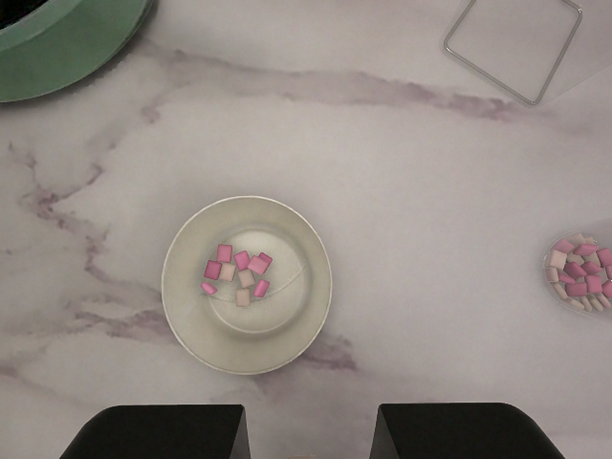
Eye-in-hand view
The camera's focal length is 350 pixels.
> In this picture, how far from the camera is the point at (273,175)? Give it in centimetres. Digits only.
29.8
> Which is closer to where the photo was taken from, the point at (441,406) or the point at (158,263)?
point at (441,406)
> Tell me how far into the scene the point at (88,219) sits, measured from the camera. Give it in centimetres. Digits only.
29.2
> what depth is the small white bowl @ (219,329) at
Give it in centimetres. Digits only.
27.5
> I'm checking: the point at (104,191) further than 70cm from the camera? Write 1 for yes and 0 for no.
0
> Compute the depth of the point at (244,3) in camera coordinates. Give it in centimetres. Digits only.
31.6
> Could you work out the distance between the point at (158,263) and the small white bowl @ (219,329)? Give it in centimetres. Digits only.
7.6
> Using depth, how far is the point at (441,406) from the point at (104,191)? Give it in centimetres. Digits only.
31.7
